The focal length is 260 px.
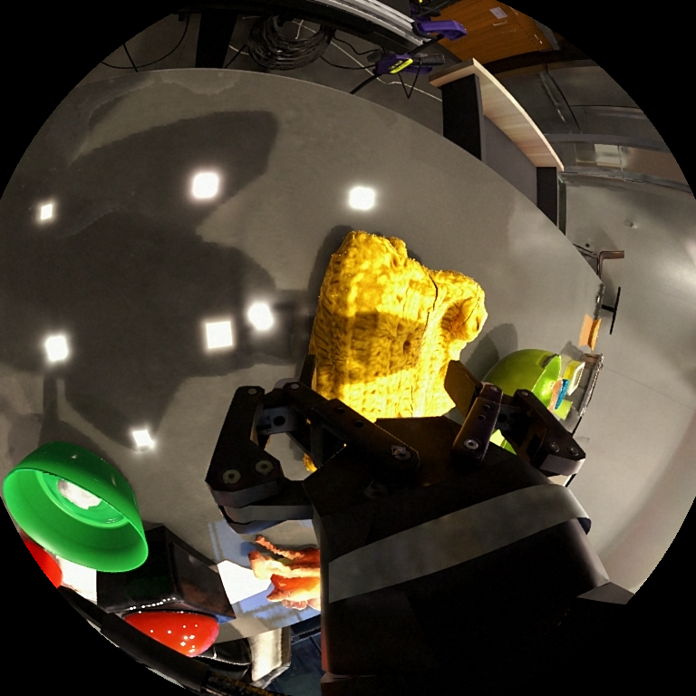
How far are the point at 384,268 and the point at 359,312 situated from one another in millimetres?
29

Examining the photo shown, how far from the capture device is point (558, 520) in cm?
2.8

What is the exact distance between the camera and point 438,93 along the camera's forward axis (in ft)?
3.451

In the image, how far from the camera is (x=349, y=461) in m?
0.080

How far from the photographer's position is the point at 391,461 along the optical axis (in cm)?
7.1

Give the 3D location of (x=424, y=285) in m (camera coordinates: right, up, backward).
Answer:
(0.046, 0.038, -0.150)

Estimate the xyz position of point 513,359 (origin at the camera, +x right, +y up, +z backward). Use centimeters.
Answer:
(20.9, -1.4, -28.4)

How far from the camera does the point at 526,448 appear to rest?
10.1 cm

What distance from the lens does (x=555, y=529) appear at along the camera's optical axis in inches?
1.07

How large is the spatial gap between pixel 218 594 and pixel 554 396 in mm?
866

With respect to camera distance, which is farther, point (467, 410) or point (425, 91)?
point (425, 91)

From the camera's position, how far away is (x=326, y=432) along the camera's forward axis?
9.4 centimetres

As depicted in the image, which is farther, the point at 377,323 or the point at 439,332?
the point at 439,332

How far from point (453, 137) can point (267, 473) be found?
0.504 meters

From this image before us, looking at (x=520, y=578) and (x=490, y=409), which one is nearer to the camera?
(x=520, y=578)

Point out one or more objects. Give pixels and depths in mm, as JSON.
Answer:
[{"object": "small green bowl", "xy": [119, 526], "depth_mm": 124}]

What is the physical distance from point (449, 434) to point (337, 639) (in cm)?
8.0

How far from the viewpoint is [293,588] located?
211 mm
